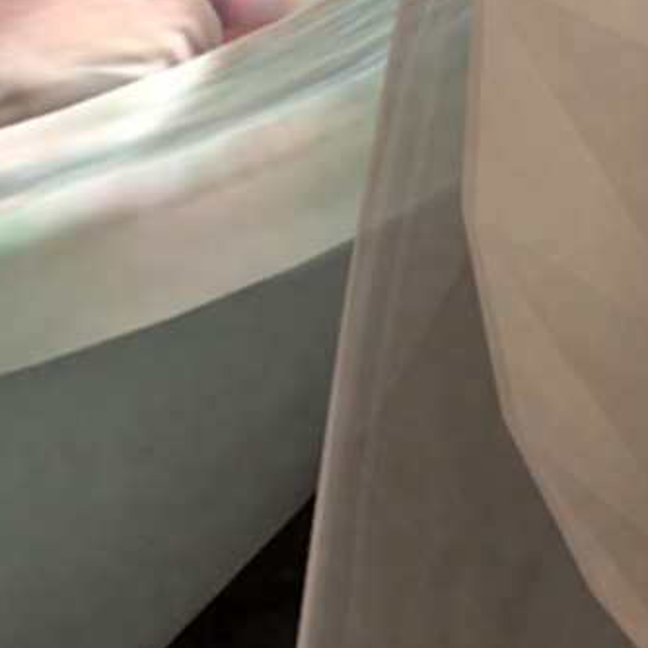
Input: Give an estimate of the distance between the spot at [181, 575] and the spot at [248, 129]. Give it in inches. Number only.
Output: 3.4
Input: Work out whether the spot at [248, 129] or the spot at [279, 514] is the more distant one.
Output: spot at [279, 514]
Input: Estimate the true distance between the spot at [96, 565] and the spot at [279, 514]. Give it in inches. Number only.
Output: 1.8
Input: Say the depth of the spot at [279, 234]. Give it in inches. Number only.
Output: 20.1
